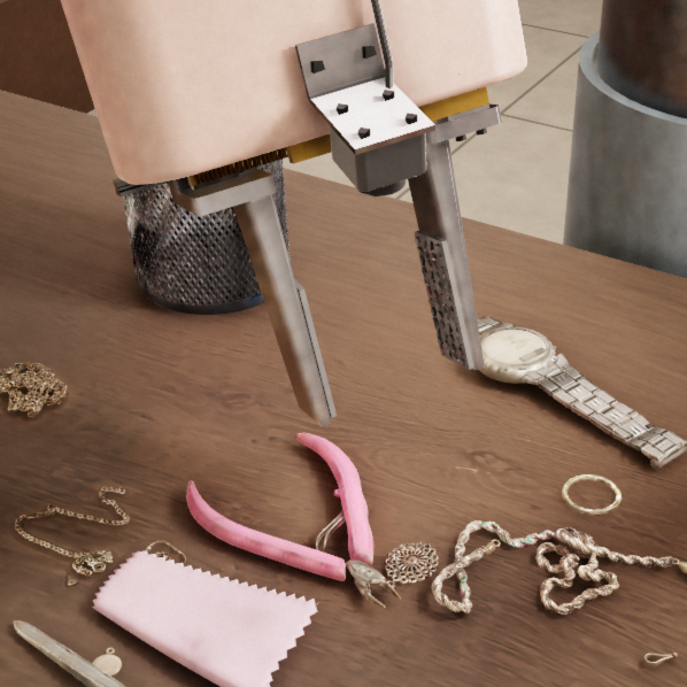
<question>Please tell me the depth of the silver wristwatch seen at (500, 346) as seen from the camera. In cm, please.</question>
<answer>61.2 cm</answer>
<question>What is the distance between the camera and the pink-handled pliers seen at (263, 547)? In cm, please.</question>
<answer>51.2 cm</answer>
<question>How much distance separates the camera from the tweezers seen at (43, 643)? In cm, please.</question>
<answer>47.7 cm</answer>
